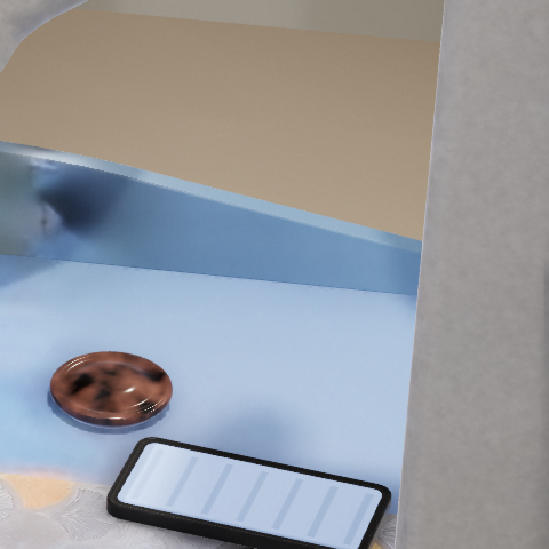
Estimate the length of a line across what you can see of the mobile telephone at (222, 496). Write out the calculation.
Physical size ~ 16.7 cm
Opposite edges: (118, 474), (380, 529)
Apparent size = sqrt((380 - 118)**2 + (529 - 474)**2) = 268 px
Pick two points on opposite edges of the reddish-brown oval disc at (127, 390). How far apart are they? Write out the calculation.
Physical size ~ 7.8 cm
Opposite edges: (50, 390), (172, 390)
Apparent size = 172 - 50 = 122 px
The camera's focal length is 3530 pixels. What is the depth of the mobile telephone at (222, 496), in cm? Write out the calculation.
Distance from the camera = focal length * physical size / apparent size = 3530 * 16.7 / 268 = 220.0 cm
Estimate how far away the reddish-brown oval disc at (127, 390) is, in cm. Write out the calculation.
Distance from the camera = focal length * physical size / apparent size = 3530 * 7.8 / 122 = 225.7 cm
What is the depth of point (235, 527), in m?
2.139
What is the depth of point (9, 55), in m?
2.092
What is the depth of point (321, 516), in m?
2.152
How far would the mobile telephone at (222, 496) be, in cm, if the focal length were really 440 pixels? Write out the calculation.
Distance from the camera = focal length * physical size / apparent size = 440 * 16.7 / 268 = 27.4 cm
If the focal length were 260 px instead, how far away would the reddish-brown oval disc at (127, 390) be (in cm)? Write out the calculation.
Distance from the camera = focal length * physical size / apparent size = 260 * 7.8 / 122 = 16.6 cm
